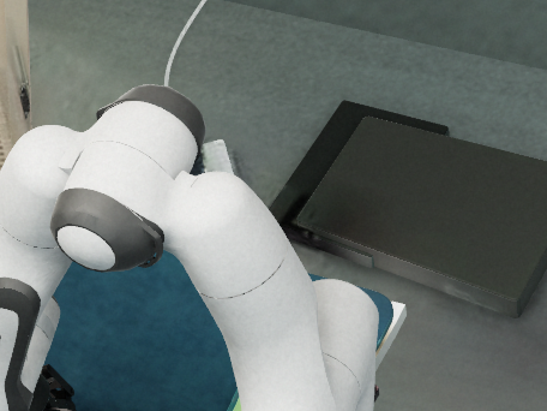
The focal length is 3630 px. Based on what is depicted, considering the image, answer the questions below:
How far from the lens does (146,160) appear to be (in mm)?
3762

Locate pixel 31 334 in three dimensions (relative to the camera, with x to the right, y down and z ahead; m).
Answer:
(-0.265, 0.141, 3.976)

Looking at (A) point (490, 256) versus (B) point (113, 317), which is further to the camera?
(A) point (490, 256)

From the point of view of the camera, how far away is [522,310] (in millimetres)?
5436

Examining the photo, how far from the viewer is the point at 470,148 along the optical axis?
18.453 ft

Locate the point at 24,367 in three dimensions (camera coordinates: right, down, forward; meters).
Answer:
(-0.279, 0.181, 4.064)

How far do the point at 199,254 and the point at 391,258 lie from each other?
68.83 inches

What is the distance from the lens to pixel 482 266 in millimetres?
5457

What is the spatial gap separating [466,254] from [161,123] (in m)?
1.742

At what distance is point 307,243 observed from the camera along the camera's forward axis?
5576 mm

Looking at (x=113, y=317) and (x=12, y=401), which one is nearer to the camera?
(x=12, y=401)

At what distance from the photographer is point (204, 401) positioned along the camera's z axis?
14.469ft

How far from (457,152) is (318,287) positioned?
1666mm

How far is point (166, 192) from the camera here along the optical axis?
3.766 metres

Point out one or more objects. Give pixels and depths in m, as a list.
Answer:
- dark grey slab [476,206]: 5.541 m

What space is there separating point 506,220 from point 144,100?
1.781 meters

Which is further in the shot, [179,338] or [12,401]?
[179,338]

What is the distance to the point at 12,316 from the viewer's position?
12.942ft
